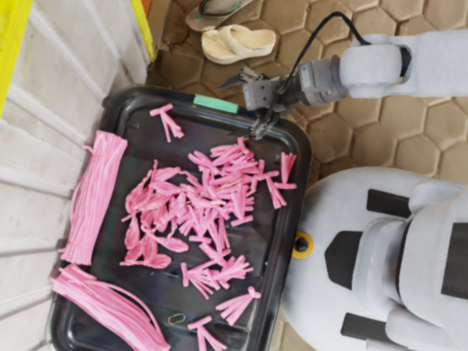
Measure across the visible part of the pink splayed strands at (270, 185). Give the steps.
Real size ≈ 8.8 cm
Endpoints: (267, 172), (276, 208)
Size in pixels = √((276 − 267)² + (208 − 172)²) = 37 px
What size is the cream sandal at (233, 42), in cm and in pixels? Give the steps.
Real size ≈ 23.9 cm
Endpoints: (203, 50), (274, 33)
Size in pixels = √((274 − 203)² + (50 − 33)²) = 73 px
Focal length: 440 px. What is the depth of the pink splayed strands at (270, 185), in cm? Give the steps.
Depth = focal length × real size ÷ size in pixels = 440 × 8.8 ÷ 37 = 104.6 cm
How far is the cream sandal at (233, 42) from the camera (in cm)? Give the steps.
Depth = focal length × real size ÷ size in pixels = 440 × 23.9 ÷ 73 = 144.1 cm
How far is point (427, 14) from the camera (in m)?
1.50
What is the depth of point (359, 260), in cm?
114.6
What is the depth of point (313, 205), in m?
1.18
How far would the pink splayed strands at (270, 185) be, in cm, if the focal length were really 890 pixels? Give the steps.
Depth = focal length × real size ÷ size in pixels = 890 × 8.8 ÷ 37 = 211.7 cm
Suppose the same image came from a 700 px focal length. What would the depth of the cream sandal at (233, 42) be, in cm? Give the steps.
Depth = focal length × real size ÷ size in pixels = 700 × 23.9 ÷ 73 = 229.2 cm
